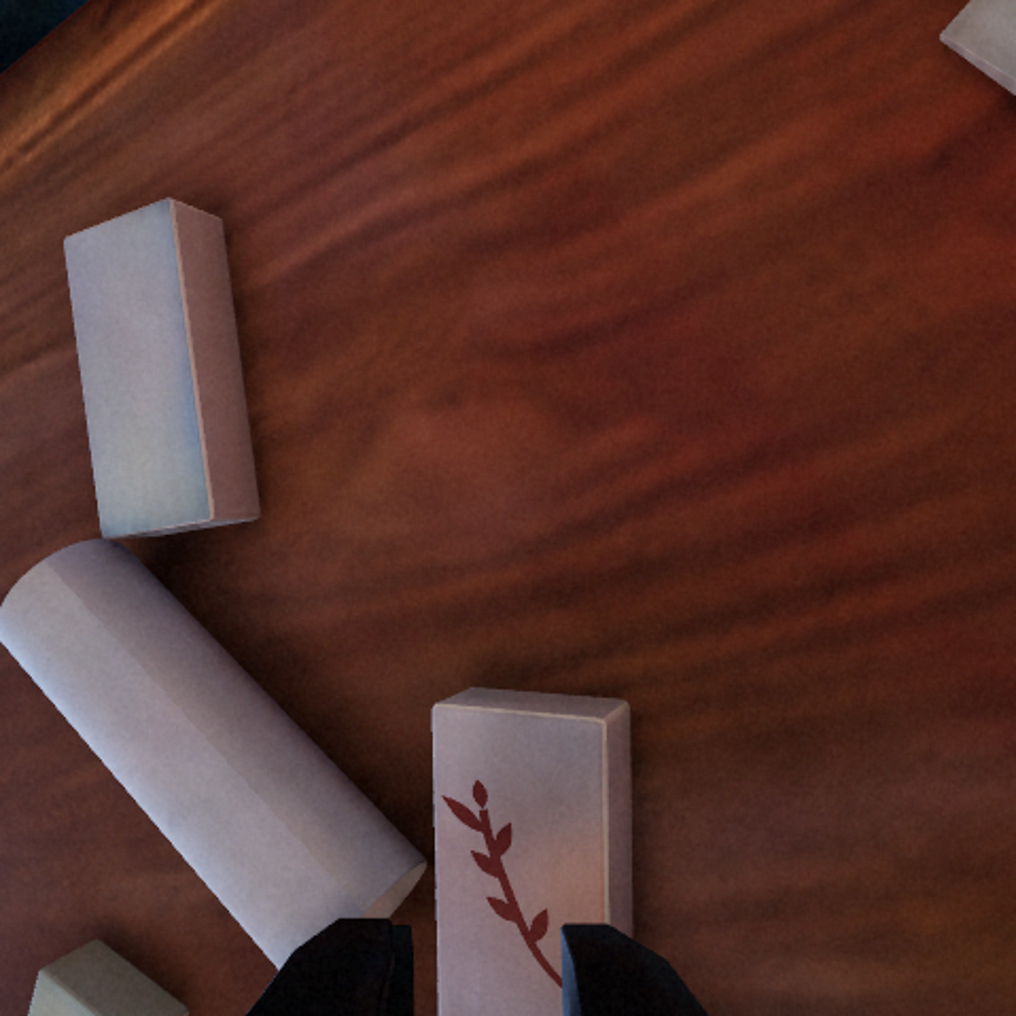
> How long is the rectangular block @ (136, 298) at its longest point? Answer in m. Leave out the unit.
0.062
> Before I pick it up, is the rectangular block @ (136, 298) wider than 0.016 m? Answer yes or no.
Yes.
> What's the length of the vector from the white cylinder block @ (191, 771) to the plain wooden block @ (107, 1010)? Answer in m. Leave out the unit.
0.073
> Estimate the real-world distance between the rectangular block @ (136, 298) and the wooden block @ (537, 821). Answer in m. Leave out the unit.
0.121
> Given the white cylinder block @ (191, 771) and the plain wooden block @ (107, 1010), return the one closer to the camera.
white cylinder block
